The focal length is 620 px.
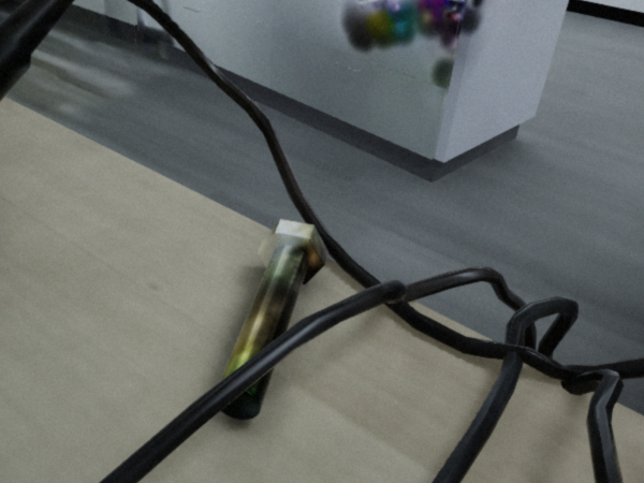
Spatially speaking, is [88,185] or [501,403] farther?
[88,185]

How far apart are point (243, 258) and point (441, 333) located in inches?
2.36

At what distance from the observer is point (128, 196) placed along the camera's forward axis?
0.657ft

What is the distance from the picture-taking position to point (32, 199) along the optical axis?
0.638 ft

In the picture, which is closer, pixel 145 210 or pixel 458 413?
pixel 458 413

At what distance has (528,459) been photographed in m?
0.130

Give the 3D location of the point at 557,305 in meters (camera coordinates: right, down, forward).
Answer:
(0.062, 0.017, 0.167)

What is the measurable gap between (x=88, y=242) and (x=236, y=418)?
0.079m

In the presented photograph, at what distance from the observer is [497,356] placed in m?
0.149

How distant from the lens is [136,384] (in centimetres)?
13.6

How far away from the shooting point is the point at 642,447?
13.5 centimetres

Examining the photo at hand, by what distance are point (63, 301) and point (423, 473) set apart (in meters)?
0.096

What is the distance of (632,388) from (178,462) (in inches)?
61.39

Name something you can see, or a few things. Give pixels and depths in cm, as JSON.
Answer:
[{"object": "small cylinder", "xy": [292, 263], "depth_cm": 15.7}]

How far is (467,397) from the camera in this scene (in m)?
0.142

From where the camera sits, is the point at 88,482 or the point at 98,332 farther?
the point at 98,332

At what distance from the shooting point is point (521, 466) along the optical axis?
0.128m

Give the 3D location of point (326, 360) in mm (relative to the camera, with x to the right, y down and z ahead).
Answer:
(1, 28, 148)
